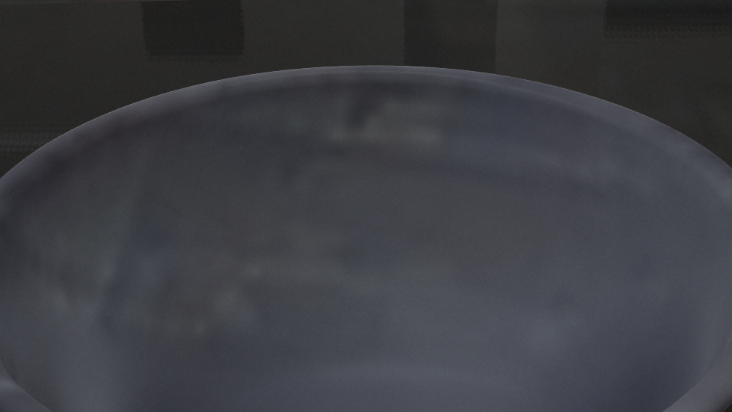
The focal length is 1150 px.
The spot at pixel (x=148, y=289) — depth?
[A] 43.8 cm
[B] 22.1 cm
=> [B]
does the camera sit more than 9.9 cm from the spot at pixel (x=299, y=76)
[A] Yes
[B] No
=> [A]
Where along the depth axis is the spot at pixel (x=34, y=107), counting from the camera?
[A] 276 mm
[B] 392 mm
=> [B]
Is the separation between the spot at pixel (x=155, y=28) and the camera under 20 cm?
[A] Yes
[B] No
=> [B]
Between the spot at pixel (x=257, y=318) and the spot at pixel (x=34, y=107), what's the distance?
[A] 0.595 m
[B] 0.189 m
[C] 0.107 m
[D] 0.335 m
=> [B]
